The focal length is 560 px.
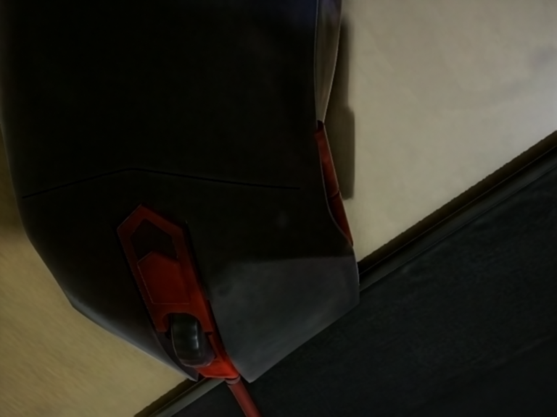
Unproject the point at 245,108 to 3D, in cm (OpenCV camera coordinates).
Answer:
(-0.5, -1.6, 8.8)

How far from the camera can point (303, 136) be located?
0.312 ft

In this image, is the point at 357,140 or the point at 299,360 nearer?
the point at 357,140

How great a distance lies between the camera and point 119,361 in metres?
0.16

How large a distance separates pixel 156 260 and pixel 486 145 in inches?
2.93

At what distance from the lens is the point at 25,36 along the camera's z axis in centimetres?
8.7

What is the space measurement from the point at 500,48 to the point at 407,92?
0.065ft

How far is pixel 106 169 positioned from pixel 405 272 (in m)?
0.08

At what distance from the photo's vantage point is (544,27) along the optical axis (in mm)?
110

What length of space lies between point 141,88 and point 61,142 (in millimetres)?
18

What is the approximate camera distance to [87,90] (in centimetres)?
8.5

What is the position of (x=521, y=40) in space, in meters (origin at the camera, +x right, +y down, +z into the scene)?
(0.049, -0.034, 0.111)

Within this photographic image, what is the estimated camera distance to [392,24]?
112 millimetres

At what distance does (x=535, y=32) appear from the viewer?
0.11 meters

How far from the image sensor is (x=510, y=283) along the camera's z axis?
132 millimetres

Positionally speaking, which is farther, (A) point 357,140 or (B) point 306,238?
(A) point 357,140

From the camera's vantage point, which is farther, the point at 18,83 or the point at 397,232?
the point at 397,232
